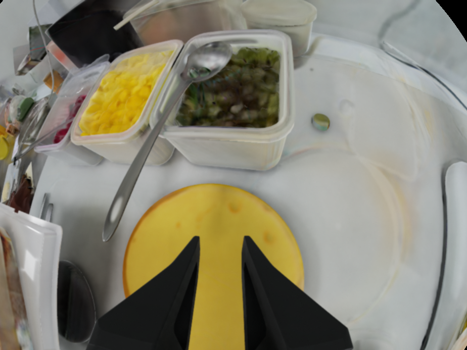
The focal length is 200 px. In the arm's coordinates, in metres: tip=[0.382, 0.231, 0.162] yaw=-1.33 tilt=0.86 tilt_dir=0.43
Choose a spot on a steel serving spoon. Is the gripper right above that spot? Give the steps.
Steel serving spoon: at (221, 52)
Where the gripper would land: (241, 248)
Offset right in the image ≈ -0.021 m
Offset up in the image ≈ 0.266 m
Image right, in the arm's axes = (cos(yaw), sin(yaw)) = (cos(-1.33), sin(-1.33)) = (0.238, -0.971)
Image up, in the arm's axes = (-sin(yaw), cos(yaw)) = (0.971, 0.238)
Move = offset right × image right + offset up × image up = -0.021 × (0.238, -0.971) + 0.266 × (0.971, 0.238) = (0.253, 0.084) m
Goal = tip + move = (0.382, 0.231) + (0.253, 0.084) = (0.635, 0.315) m
Length of the move = √(0.253² + 0.084²) = 0.267 m
Lined up (within 0.02 m)? 0.267 ≥ 0.02, so no
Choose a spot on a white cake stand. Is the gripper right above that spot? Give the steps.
White cake stand: at (35, 239)
Where the gripper would land: (241, 248)
Offset right in the image ≈ -0.197 m
Offset up in the image ≈ -0.017 m (as if seen from straight overhead; perspective puts the point's pixel above the landing spot)
Image right, in the arm's axes = (cos(yaw), sin(yaw)) = (cos(-1.33), sin(-1.33)) = (0.238, -0.971)
Image up, in the arm's axes = (-sin(yaw), cos(yaw)) = (0.971, 0.238)
Move = offset right × image right + offset up × image up = -0.197 × (0.238, -0.971) + (-0.017) × (0.971, 0.238) = (-0.063, 0.187) m
Goal = tip + move = (0.382, 0.231) + (-0.063, 0.187) = (0.319, 0.418) m
Length of the move = √((-0.063)² + 0.187²) = 0.197 m
Lined up (within 0.02 m)? 0.197 ≥ 0.02, so no
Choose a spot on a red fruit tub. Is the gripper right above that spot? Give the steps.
Red fruit tub: at (76, 87)
Where the gripper would land: (241, 248)
Offset right in the image ≈ -0.308 m
Offset up in the image ≈ 0.266 m
Image right, in the arm's axes = (cos(yaw), sin(yaw)) = (cos(-1.33), sin(-1.33)) = (0.238, -0.971)
Image up, in the arm's axes = (-sin(yaw), cos(yaw)) = (0.971, 0.238)
Move = offset right × image right + offset up × image up = -0.308 × (0.238, -0.971) + 0.266 × (0.971, 0.238) = (0.185, 0.362) m
Goal = tip + move = (0.382, 0.231) + (0.185, 0.362) = (0.567, 0.593) m
Length of the move = √(0.185² + 0.362²) = 0.407 m
Lined up (within 0.02 m)? 0.407 ≥ 0.02, so no
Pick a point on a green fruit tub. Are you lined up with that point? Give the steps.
Green fruit tub: at (263, 146)
Where the gripper would land: (241, 248)
Offset right in the image ≈ 0.025 m
Offset up in the image ≈ 0.099 m
Image right, in the arm's axes = (cos(yaw), sin(yaw)) = (cos(-1.33), sin(-1.33)) = (0.238, -0.971)
Image up, in the arm's axes = (-sin(yaw), cos(yaw)) = (0.971, 0.238)
Move = offset right × image right + offset up × image up = 0.025 × (0.238, -0.971) + 0.099 × (0.971, 0.238) = (0.102, -0.001) m
Goal = tip + move = (0.382, 0.231) + (0.102, -0.001) = (0.484, 0.230) m
Length of the move = √(0.102² + (-0.001)²) = 0.102 m
Lined up (within 0.02 m)? 0.102 ≥ 0.02, so no
